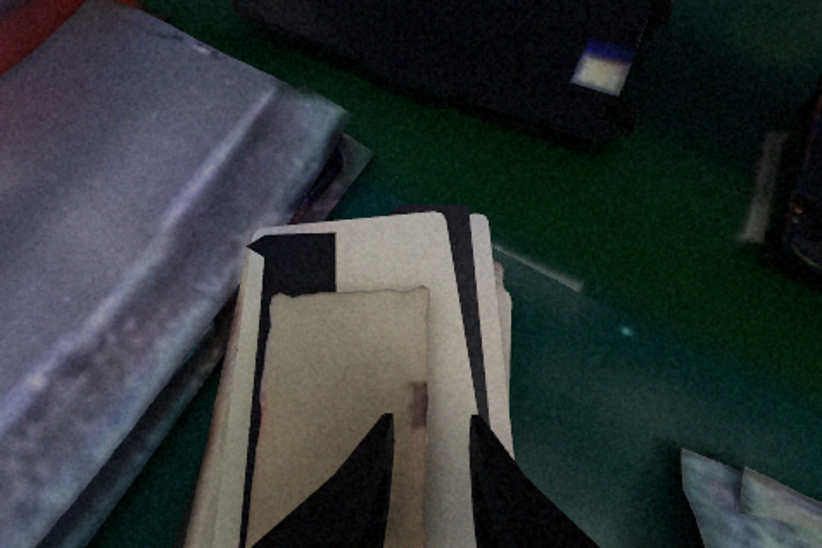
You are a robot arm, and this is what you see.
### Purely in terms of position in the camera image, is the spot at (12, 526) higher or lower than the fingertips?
lower

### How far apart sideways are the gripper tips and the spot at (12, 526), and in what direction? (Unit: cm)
left: 18.3 cm

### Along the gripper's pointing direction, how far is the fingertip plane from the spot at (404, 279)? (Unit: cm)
about 8.2 cm

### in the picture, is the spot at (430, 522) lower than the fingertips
yes

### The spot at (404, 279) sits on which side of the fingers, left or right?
left

